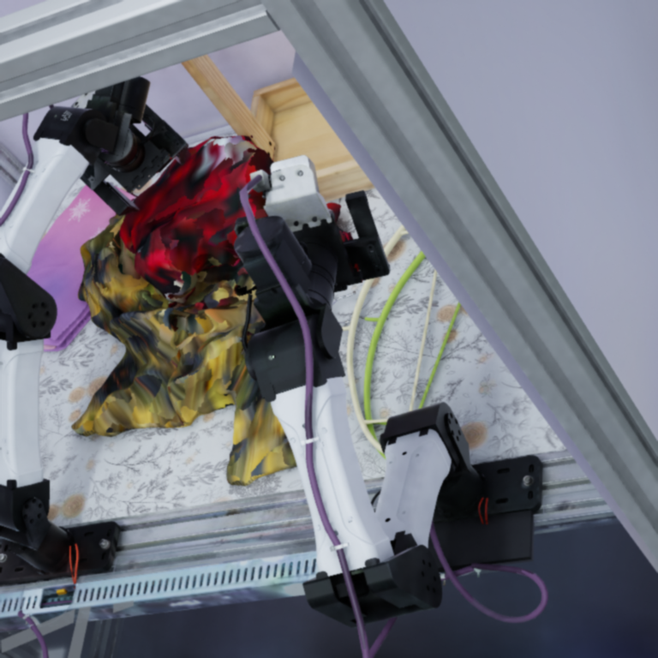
d(the green hanger at column 367, row 400, the cream hanger at column 361, row 421)	0.04 metres
sensor-to-point column 83, row 533 distance	1.93 metres
direct distance point column 64, row 395–point column 593, row 267	1.14 metres
